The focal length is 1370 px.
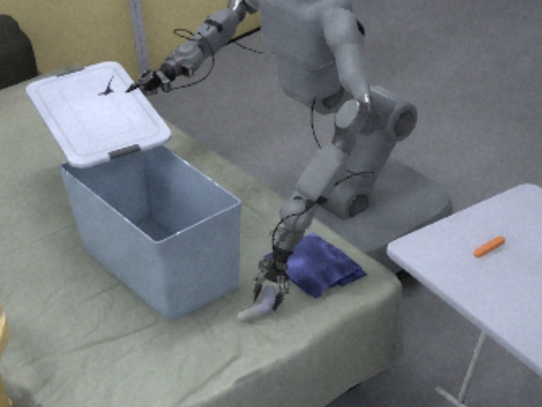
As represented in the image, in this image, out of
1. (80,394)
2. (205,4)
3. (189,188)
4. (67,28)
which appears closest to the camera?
(80,394)

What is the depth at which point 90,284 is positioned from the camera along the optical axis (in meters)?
4.457

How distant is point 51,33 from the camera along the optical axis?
600.3 cm

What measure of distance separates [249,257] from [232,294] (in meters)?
0.199

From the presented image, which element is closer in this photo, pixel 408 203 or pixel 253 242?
pixel 253 242

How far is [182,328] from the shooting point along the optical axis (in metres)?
4.244

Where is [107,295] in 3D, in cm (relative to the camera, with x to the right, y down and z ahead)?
(-52.5, 29.8, 440.2)

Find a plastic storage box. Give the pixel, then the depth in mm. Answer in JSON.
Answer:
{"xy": [185, 235], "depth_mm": 4117}

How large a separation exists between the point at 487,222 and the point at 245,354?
0.828 m

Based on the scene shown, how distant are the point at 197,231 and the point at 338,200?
0.956 m

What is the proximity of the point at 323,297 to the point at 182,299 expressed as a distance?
44.7cm

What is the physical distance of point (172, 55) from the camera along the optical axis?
188.86 inches

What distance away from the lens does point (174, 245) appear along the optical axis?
4.106 m

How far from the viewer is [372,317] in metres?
4.311

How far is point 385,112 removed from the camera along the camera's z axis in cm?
489.8

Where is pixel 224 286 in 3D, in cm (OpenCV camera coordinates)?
(-14.7, 26.2, 434.8)

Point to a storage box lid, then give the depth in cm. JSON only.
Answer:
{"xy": [81, 130], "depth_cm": 449.3}

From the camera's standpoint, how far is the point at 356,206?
16.361 ft

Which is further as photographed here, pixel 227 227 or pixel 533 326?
pixel 227 227
